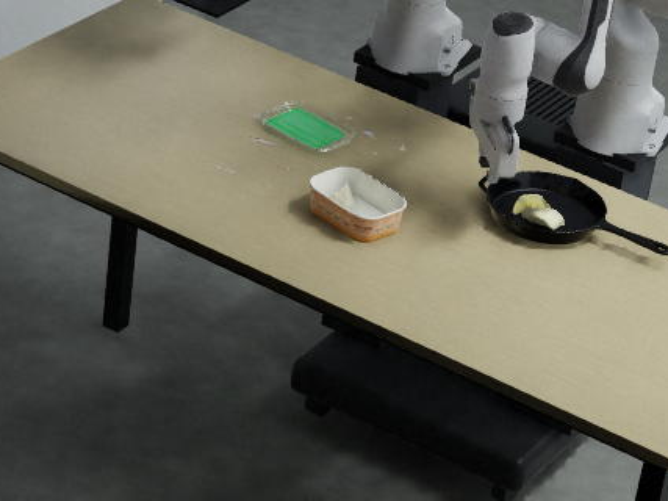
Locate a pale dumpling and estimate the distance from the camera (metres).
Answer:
(554, 218), 4.473 metres

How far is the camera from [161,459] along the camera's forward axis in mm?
5026

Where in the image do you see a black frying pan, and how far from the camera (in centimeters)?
(581, 218), 452.6 centimeters

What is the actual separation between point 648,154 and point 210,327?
1.16 metres

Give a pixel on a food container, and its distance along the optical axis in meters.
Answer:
[365, 221], 4.345 meters

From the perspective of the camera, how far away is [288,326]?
18.032 ft

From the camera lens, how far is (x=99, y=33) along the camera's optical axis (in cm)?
493.2

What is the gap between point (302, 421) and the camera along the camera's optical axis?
5.20m

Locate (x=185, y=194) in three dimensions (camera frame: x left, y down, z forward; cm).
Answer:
(25.8, -9.6, 444.0)

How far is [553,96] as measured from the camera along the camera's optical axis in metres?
5.13

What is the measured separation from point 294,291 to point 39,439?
1004 mm

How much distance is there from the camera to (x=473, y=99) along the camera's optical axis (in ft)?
14.42

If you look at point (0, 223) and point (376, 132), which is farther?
point (0, 223)

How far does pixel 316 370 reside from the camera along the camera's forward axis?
5118 mm

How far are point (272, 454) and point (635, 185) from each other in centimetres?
91.3

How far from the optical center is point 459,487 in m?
5.07

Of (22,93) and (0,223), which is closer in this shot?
(22,93)

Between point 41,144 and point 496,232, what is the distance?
0.82 m

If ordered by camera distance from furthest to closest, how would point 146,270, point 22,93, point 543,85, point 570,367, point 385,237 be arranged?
point 146,270, point 543,85, point 22,93, point 385,237, point 570,367

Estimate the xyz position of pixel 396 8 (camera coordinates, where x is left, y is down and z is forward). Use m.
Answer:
(-0.119, -0.460, 4.867)
